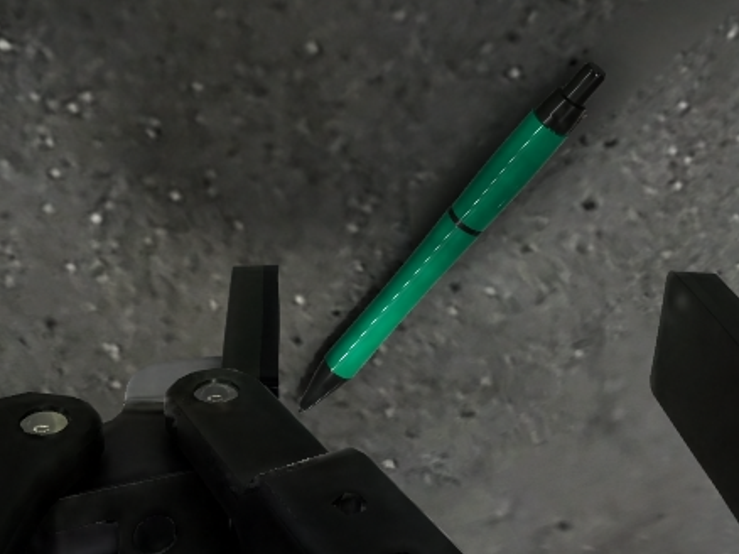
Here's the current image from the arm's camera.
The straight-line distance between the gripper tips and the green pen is 116 mm.
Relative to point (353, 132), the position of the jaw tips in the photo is lower.
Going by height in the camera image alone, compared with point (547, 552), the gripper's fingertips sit higher.
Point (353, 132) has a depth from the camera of 276 mm.
